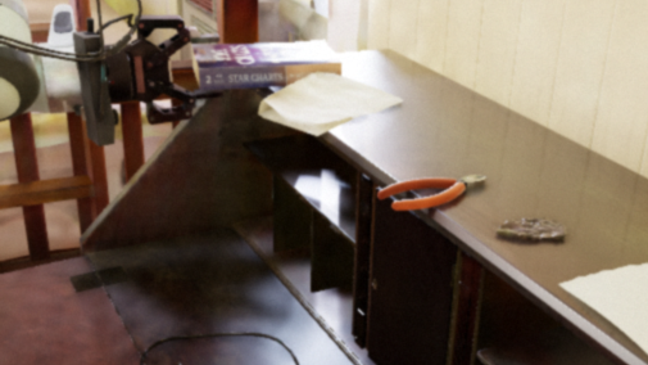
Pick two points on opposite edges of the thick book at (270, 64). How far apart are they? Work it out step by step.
True span: about 19.8 cm
Opposite edges: (192, 67), (341, 62)
Span in the image = sqrt((341 - 192)^2 + (67 - 62)^2) = 149 px
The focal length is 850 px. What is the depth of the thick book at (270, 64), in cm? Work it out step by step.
Distance from the camera = focal length * true span / span in the image = 850 * 19.8 / 149 = 113.0 cm
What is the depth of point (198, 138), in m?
1.235
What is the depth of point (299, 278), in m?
1.185
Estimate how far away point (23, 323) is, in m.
1.060
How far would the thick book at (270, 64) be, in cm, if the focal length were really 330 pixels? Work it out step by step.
Distance from the camera = focal length * true span / span in the image = 330 * 19.8 / 149 = 43.9 cm
